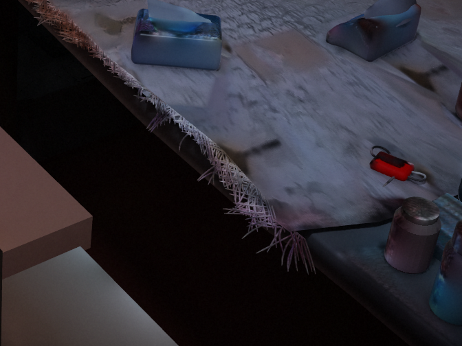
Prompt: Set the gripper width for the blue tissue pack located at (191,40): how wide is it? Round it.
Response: 0.1 m

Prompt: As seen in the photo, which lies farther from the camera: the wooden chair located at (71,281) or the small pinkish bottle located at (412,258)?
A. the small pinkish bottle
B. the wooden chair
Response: B

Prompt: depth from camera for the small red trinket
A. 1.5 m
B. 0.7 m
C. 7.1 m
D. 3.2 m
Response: A

